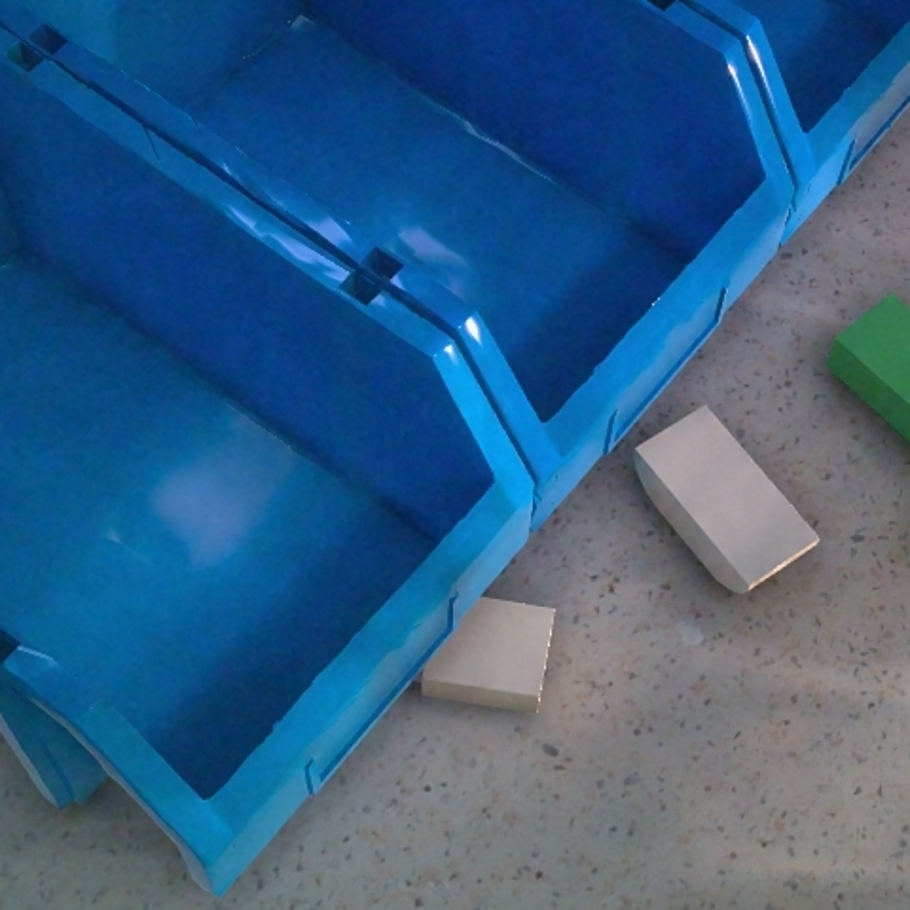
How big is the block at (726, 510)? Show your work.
Physical span ~ 6.5 cm
Endpoints: (659, 432), (778, 570)
Span in pixels = sqrt((778 - 659)**2 + (570 - 432)**2) = 182 px
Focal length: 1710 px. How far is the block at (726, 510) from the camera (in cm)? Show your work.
Depth = focal length * physical span / span in pixels = 1710 * 6.5 / 182 = 61.1 cm
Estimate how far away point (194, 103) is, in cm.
66.3
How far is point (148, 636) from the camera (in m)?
0.558
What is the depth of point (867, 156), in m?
0.701
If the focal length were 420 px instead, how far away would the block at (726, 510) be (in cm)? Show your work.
Depth = focal length * physical span / span in pixels = 420 * 6.5 / 182 = 15.0 cm
